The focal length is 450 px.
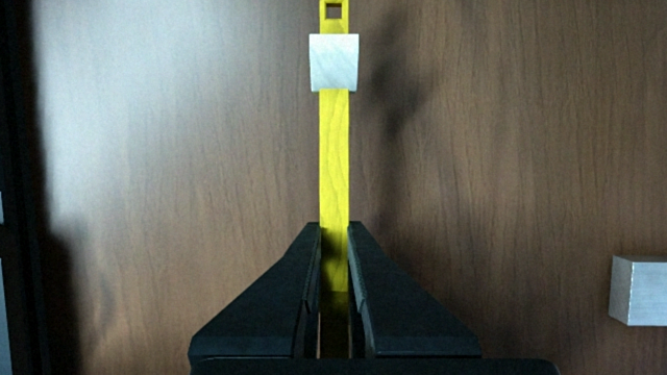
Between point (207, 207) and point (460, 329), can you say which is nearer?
point (460, 329)

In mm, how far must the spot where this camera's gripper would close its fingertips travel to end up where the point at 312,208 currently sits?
49

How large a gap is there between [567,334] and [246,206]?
0.170m

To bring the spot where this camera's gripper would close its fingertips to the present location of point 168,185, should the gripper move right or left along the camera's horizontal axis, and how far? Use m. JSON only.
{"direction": "left", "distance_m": 0.076}

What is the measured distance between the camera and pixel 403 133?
0.211 metres

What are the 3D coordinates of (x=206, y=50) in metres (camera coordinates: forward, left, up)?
(0.203, 0.057, 0.062)

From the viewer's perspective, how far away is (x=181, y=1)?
0.200m

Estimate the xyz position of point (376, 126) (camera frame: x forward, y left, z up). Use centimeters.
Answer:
(21.0, -2.0, 2.8)

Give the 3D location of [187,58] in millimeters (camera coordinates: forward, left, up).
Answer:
(203, 66, 58)

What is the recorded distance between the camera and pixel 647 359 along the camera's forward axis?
0.748ft

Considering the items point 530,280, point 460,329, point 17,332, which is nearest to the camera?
point 460,329

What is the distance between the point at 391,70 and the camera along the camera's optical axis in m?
0.208

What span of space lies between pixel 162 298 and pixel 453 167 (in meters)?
0.151

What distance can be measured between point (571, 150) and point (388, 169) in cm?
8.9

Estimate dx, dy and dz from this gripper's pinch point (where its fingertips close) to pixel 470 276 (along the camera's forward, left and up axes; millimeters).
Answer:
(54, -66, -25)

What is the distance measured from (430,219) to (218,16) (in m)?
0.135

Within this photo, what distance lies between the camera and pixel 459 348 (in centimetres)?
8.6

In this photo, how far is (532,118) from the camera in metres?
0.214

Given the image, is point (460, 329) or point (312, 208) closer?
point (460, 329)

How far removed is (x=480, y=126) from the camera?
0.213 m

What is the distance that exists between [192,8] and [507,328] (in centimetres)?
21.2

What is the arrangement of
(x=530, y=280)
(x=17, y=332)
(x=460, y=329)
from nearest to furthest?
(x=460, y=329), (x=17, y=332), (x=530, y=280)

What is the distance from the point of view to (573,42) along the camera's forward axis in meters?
0.212

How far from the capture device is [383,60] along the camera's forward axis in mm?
208

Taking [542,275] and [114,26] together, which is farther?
[542,275]

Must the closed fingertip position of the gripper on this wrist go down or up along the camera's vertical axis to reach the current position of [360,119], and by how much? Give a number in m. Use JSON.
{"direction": "up", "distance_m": 0.050}

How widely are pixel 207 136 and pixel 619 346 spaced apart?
22.7cm
